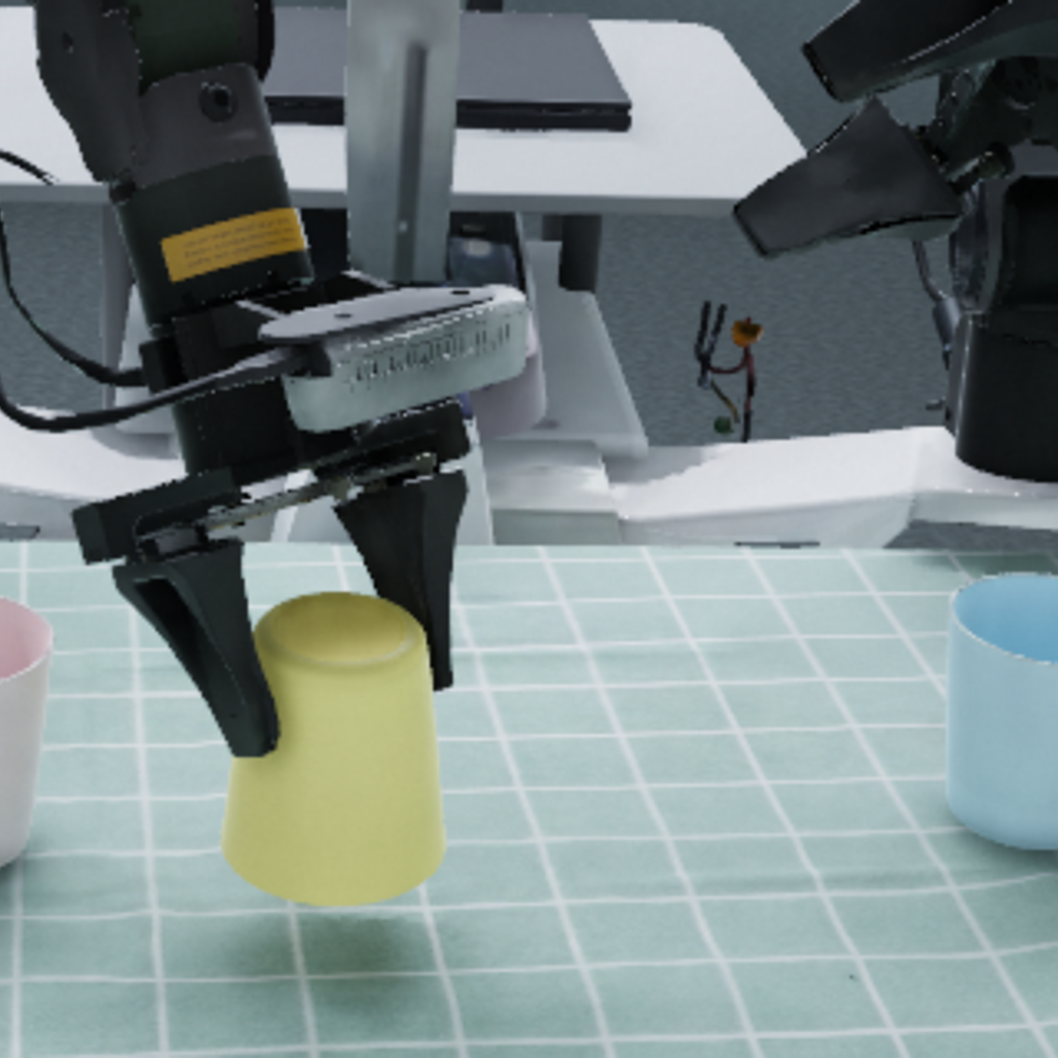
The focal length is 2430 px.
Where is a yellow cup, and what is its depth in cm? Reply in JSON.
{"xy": [368, 798], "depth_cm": 77.5}
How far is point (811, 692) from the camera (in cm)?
99.4
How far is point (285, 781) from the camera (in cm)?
77.6
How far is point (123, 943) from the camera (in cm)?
82.1
